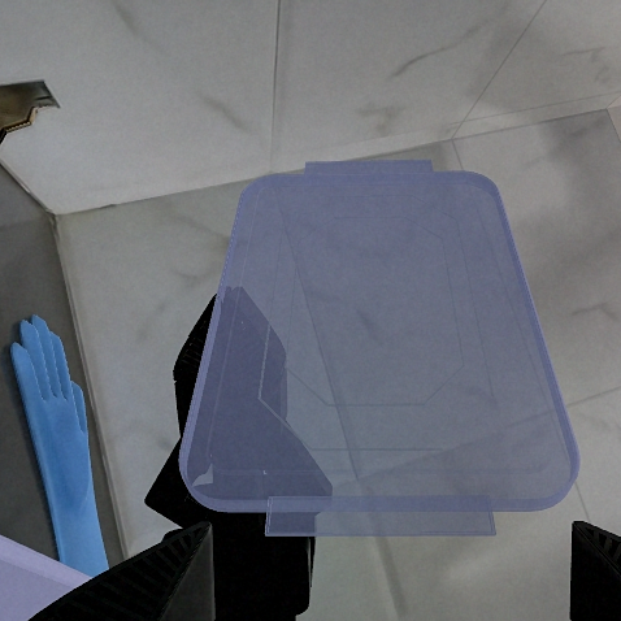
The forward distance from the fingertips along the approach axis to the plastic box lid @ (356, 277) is 10.1 centimetres.
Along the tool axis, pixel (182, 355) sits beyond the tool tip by 10.2 centimetres.
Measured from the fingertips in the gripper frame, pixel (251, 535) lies 6.1 centimetres to the left, 5.8 centimetres down and 10.9 centimetres forward.
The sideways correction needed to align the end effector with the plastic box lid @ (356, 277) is 0.7 centimetres to the left.
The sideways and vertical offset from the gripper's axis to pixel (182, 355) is 9.2 centimetres to the left and 3.7 centimetres up.
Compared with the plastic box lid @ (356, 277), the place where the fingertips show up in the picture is lower.
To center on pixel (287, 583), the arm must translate left.
